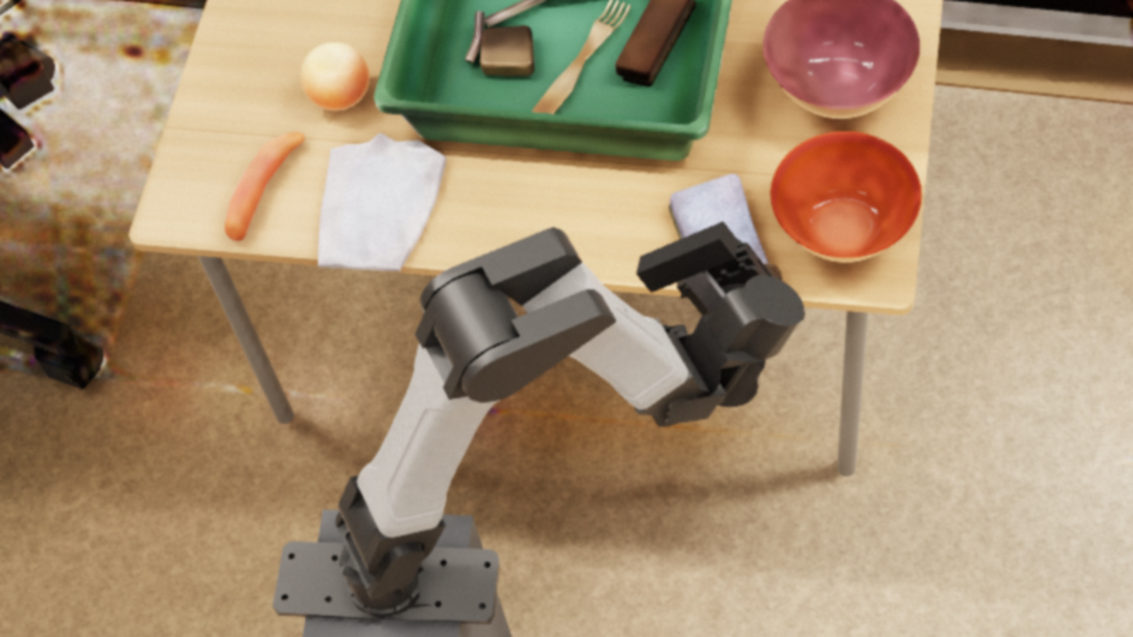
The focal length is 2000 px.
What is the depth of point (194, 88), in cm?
209.0
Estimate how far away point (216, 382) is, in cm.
243.7
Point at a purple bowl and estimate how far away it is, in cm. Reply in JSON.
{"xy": [858, 71], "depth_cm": 205.1}
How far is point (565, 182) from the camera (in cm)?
200.9
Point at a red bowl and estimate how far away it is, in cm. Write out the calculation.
Position in the image: (839, 206)
Opposite edges: (796, 145), (894, 242)
Size in pixels = √((894 - 796)² + (242 - 145)²) = 138 px
True size ≈ 13.5 cm
Distance = focal length · true size / size in pixels = 2000 · 13.5 / 138 = 195.7 cm
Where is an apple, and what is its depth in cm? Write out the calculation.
Position in the image: (341, 74)
Opposite edges: (299, 76), (369, 76)
Size in pixels = 369 - 299 = 70 px
True size ≈ 7.1 cm
Distance = focal length · true size / size in pixels = 2000 · 7.1 / 70 = 202.9 cm
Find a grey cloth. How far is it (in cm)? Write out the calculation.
Position in the image: (366, 188)
Opposite edges: (323, 195), (430, 213)
Size in pixels = √((430 - 323)² + (213 - 195)²) = 109 px
True size ≈ 11.2 cm
Distance = focal length · true size / size in pixels = 2000 · 11.2 / 109 = 205.5 cm
